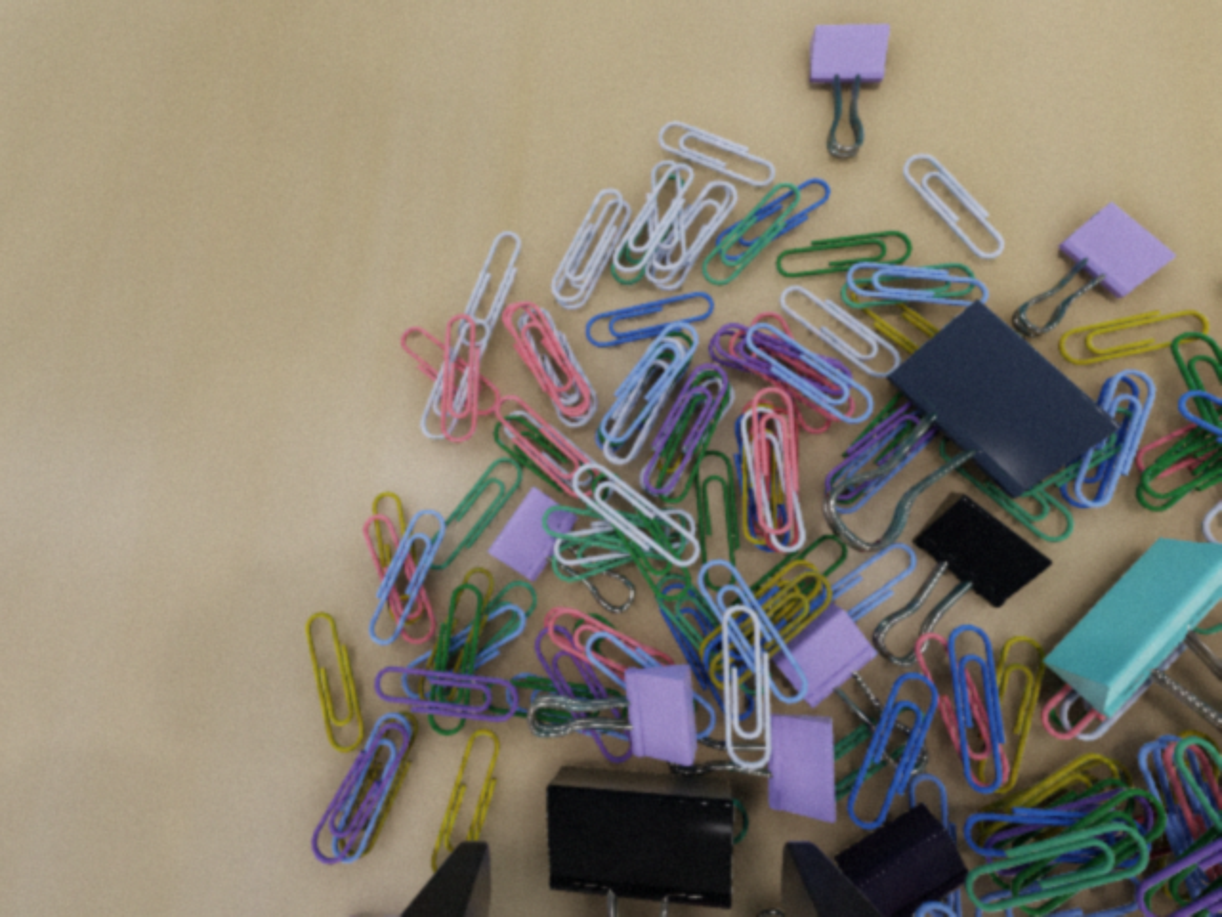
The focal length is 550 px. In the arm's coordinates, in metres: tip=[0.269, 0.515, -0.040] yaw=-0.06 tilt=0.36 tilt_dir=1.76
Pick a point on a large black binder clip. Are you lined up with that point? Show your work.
Large black binder clip: pixel (657, 851)
Where the gripper would land: (638, 830)
Offset right in the image ≈ 0.003 m
Offset up in the image ≈ -0.003 m
Image right, in the arm's axes = (cos(yaw), sin(yaw)) = (cos(-0.06), sin(-0.06)) = (0.998, -0.060)
Image up, in the arm's axes = (-sin(yaw), cos(yaw)) = (0.060, 0.998)
Move = offset right · image right + offset up · image up = 0.003 · (0.998, -0.060) + (-0.003) · (0.060, 0.998) = (0.003, -0.003) m
Goal = tip + move = (0.269, 0.515) + (0.003, -0.003) = (0.272, 0.512) m
Distance to move = √(0.003² + (-0.003)²) = 0.004 m
Lined up (within 0.02 m)? 0.004 < 0.02, so yes
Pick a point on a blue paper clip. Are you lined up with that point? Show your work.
Blue paper clip: pixel (921, 295)
Where the gripper would land: (638, 830)
Offset right in the image ≈ 0.058 m
Offset up in the image ≈ 0.099 m
Image right, in the arm's axes = (cos(yaw), sin(yaw)) = (cos(-0.06), sin(-0.06)) = (0.998, -0.060)
Image up, in the arm's axes = (-sin(yaw), cos(yaw)) = (0.060, 0.998)
Move = offset right · image right + offset up · image up = 0.058 · (0.998, -0.060) + 0.099 · (0.060, 0.998) = (0.064, 0.095) m
Goal = tip + move = (0.269, 0.515) + (0.064, 0.095) = (0.333, 0.610) m
Distance to move = √(0.064² + 0.095²) = 0.115 m
Lined up (within 0.02 m)? 0.115 ≥ 0.02, so no
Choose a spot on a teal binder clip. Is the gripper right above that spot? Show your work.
Teal binder clip: pixel (1117, 660)
Where the gripper would land: (638, 830)
Offset right in the image ≈ 0.077 m
Offset up in the image ≈ 0.030 m
Image right, in the arm's axes = (cos(yaw), sin(yaw)) = (cos(-0.06), sin(-0.06)) = (0.998, -0.060)
Image up, in the arm's axes = (-sin(yaw), cos(yaw)) = (0.060, 0.998)
Move = offset right · image right + offset up · image up = 0.077 · (0.998, -0.060) + 0.030 · (0.060, 0.998) = (0.079, 0.025) m
Goal = tip + move = (0.269, 0.515) + (0.079, 0.025) = (0.348, 0.540) m
Distance to move = √(0.079² + 0.025²) = 0.083 m
Lined up (within 0.02 m)? 0.083 ≥ 0.02, so no
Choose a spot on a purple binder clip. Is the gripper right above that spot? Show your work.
Purple binder clip: pixel (841, 656)
Where the gripper would land: (638, 830)
Offset right in the image ≈ 0.037 m
Offset up in the image ≈ 0.028 m
Image right, in the arm's axes = (cos(yaw), sin(yaw)) = (cos(-0.06), sin(-0.06)) = (0.998, -0.060)
Image up, in the arm's axes = (-sin(yaw), cos(yaw)) = (0.060, 0.998)
Move = offset right · image right + offset up · image up = 0.037 · (0.998, -0.060) + 0.028 · (0.060, 0.998) = (0.039, 0.026) m
Goal = tip + move = (0.269, 0.515) + (0.039, 0.026) = (0.308, 0.541) m
Distance to move = √(0.039² + 0.026²) = 0.047 m
Lined up (within 0.02 m)? 0.047 ≥ 0.02, so no
